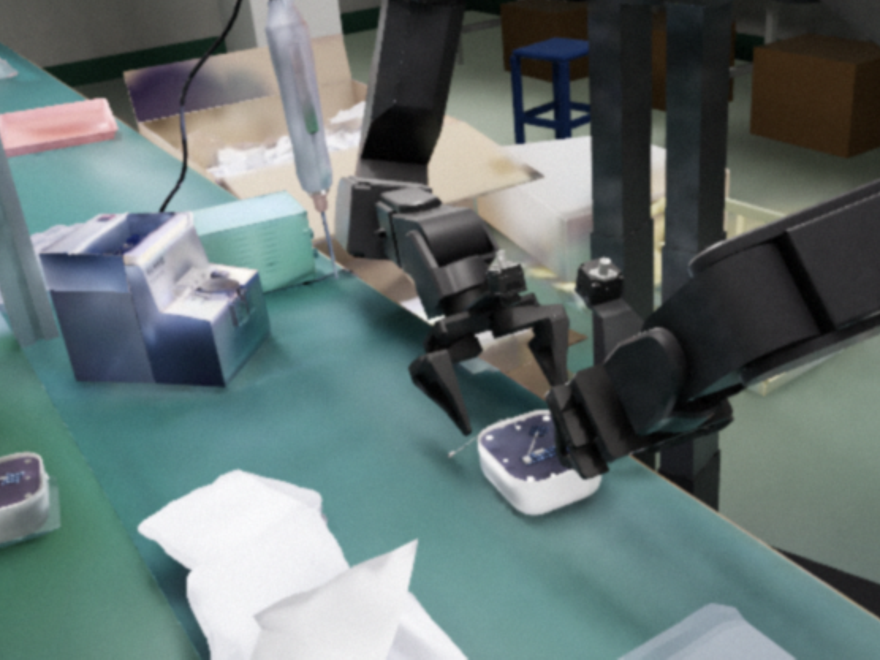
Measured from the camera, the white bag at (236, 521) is 816 millimeters away.
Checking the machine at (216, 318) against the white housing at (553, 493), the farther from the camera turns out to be the machine.
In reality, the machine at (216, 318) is 229 millimeters wide.
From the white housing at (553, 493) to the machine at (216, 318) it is 439 millimeters.
